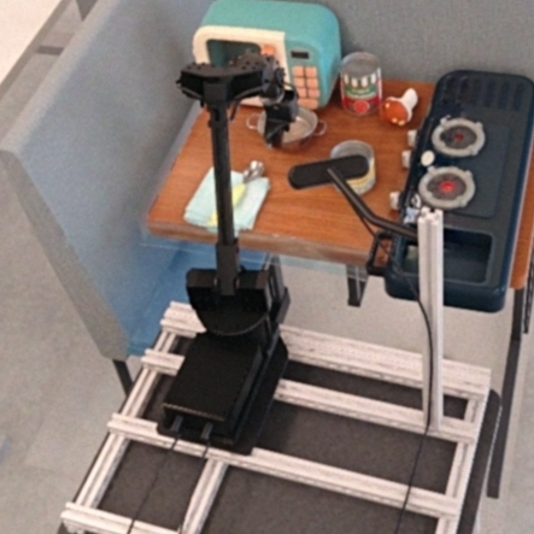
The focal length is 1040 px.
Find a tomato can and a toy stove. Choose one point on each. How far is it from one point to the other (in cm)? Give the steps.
Tomato can: pixel (362, 80), depth ~ 169.6 cm
Toy stove: pixel (481, 147), depth ~ 159.9 cm
Gap in the image plane ~ 21.1 cm
Depth gap = 169.6 - 159.9 = 9.7 cm
Distance = sqrt(gap in the image plane**2 + depth gap**2) = sqrt(21.1**2 + 9.7**2) = 23.2 cm
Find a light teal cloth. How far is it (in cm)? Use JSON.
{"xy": [242, 207], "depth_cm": 160.6}
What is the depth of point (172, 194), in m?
1.65
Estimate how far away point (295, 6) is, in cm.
172.4
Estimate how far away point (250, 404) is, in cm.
132.7
